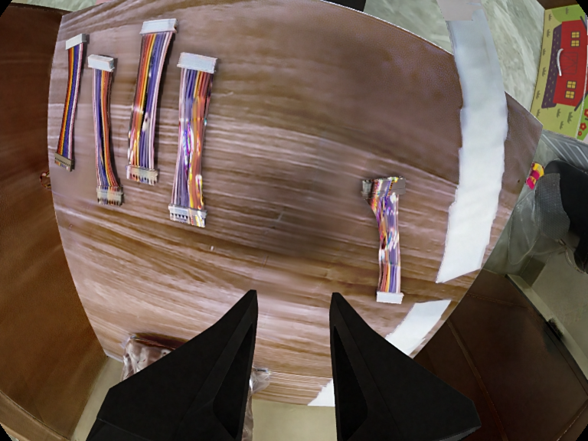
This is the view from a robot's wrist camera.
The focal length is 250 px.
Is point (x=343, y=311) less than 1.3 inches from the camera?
nope
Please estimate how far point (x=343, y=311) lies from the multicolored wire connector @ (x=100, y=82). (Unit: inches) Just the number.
7.8
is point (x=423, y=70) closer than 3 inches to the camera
nope
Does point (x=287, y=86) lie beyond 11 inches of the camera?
nope
